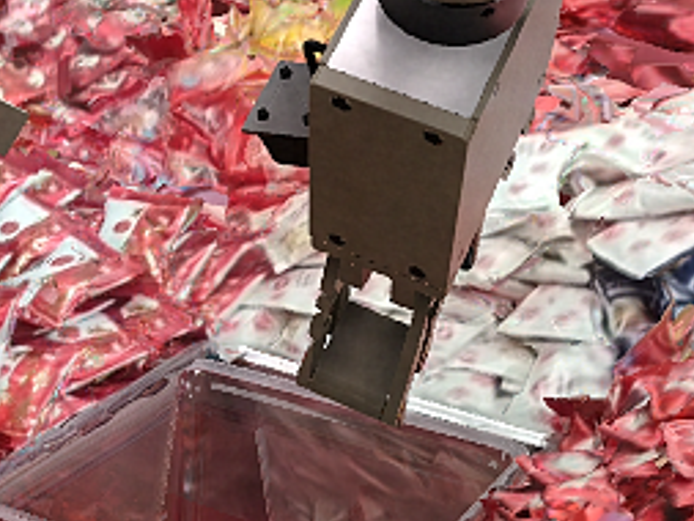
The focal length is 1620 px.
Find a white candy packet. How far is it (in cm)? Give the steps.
Position in the image: (549, 303)
Edges: (512, 312), (589, 312)
Apparent size = 589 − 512 = 77 px
True size ≈ 4.1 cm
Distance = focal length × true size / apparent size = 1620 × 4.1 / 77 = 86.3 cm
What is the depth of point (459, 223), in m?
0.405
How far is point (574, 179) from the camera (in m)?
0.902
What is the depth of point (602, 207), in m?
0.860
